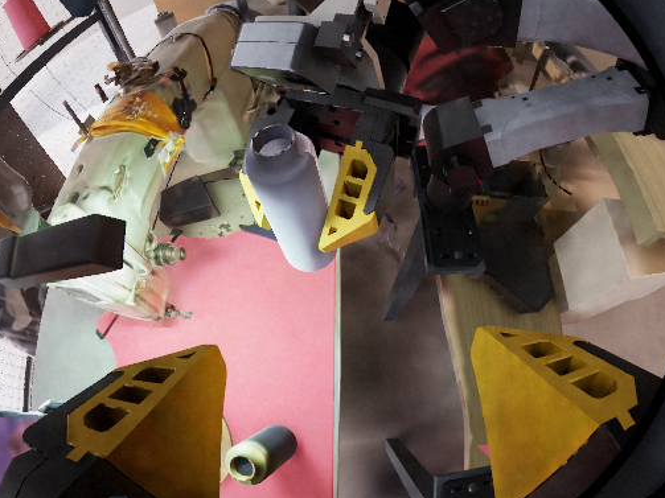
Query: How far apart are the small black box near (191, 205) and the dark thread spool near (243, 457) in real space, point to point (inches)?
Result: Looks like 12.7 inches.
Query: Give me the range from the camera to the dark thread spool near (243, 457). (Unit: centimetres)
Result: It's 18.1 centimetres away.
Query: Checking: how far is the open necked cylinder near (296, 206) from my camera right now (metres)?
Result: Somewhere near 0.143 metres.
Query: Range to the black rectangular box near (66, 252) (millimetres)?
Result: The depth is 91 millimetres.
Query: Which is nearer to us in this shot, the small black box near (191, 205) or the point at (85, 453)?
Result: That's the point at (85, 453).
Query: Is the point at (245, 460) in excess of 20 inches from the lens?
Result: no
